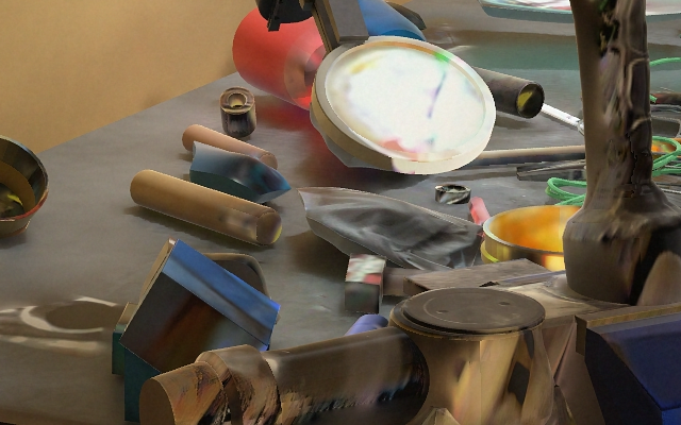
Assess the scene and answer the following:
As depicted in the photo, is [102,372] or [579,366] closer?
[579,366]

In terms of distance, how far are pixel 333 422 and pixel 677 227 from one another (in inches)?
8.06

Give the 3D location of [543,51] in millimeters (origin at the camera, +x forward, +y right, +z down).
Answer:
(2498, 215, -171)

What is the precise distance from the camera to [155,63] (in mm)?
2260

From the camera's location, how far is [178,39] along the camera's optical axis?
230.1 cm

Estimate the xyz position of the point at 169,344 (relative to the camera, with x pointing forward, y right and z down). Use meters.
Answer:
(1.342, -0.097, 0.075)

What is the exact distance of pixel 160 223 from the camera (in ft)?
5.806

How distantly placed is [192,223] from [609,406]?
2.219 feet

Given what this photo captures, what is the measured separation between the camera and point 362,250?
1.639 m

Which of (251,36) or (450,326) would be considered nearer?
(450,326)

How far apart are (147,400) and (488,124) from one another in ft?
1.262

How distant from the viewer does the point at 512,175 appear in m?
1.939

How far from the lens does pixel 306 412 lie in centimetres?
109.1

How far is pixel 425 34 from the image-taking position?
101.58 inches

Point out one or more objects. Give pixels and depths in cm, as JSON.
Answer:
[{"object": "white red block", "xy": [361, 293], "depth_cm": 156.5}, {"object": "tan cylinder", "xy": [220, 216], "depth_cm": 172.6}, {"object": "white tub lid", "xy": [401, 88], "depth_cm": 141.0}]

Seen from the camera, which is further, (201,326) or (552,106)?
(552,106)

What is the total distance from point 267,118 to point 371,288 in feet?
1.946

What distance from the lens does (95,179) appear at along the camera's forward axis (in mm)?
1893
